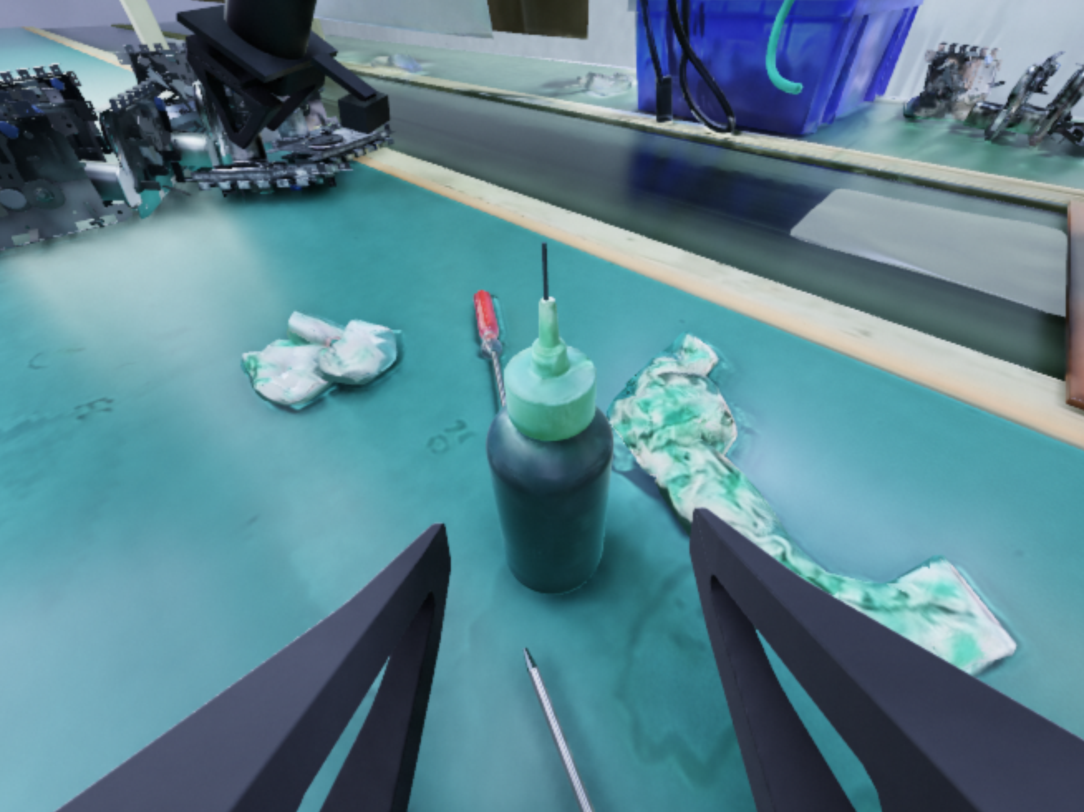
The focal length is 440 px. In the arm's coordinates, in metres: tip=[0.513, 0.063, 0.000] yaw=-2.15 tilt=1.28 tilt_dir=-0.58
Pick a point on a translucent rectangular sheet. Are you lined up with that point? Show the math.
Translucent rectangular sheet: at (940, 244)
Spot straight below the gripper: (570, 614)
Offset right in the image ≈ 0.304 m
Offset up in the image ≈ 0.264 m
Image right, in the arm's axes = (cos(yaw), sin(yaw)) = (cos(-2.15), sin(-2.15)) = (-0.547, -0.837)
Image up, in the arm's axes = (-sin(yaw), cos(yaw)) = (0.837, -0.547)
Move = offset right · image right + offset up · image up = 0.304 · (-0.547, -0.837) + 0.264 · (0.837, -0.547) = (0.055, -0.399) m
Goal = tip + move = (0.513, 0.063) + (0.055, -0.399) = (0.568, -0.336) m
Distance to move = √(0.055² + (-0.399)²) = 0.403 m
Lined up (within 0.02 m)? 0.403 ≥ 0.02, so no
